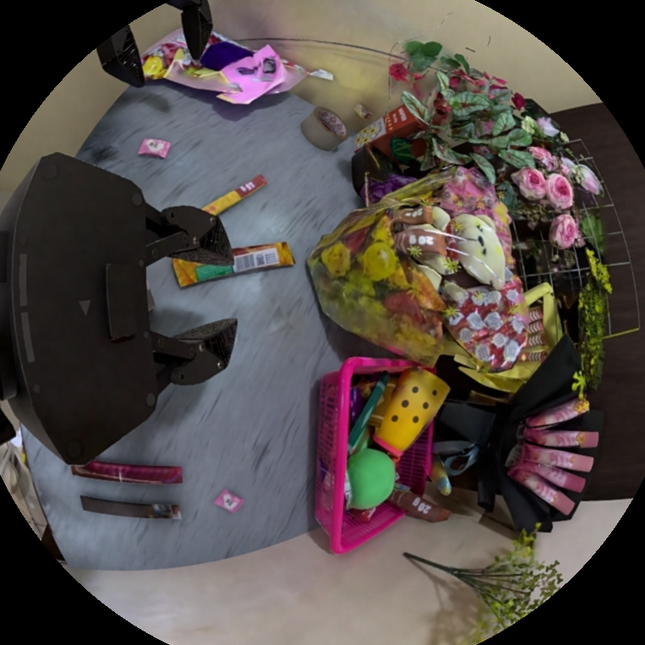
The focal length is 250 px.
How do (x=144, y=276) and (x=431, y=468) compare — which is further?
(x=431, y=468)

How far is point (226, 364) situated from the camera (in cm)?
15.5

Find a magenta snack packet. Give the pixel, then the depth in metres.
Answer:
(112, 473), 0.156 metres

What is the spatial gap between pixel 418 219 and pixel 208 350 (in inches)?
9.52

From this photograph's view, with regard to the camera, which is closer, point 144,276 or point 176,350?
point 144,276

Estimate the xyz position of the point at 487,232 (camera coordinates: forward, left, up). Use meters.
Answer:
(0.238, -0.200, 0.109)

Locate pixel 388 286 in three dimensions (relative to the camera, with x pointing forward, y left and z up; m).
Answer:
(0.272, -0.075, 0.041)

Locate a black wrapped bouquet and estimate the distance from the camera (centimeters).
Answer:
[549,454], 22.9 centimeters

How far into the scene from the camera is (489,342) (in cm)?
24.3

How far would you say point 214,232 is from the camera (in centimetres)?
13.7

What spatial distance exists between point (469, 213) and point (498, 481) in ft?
1.39

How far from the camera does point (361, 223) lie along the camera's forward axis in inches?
11.21

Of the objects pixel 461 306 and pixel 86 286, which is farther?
pixel 461 306

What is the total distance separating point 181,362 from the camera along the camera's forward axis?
112 mm

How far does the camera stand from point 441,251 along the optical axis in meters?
0.24

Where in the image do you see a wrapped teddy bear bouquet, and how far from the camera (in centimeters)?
(396,260), 25.3 centimeters

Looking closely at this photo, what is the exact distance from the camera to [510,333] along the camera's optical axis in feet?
0.77

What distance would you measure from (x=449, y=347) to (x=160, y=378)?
43.7 centimetres

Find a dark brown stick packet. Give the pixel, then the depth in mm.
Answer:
[155, 510], 176 mm

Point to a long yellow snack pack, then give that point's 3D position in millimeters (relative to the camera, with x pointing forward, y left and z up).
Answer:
[224, 203], at (271, 125, 152)

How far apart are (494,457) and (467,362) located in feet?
0.58

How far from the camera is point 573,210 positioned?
0.686 feet
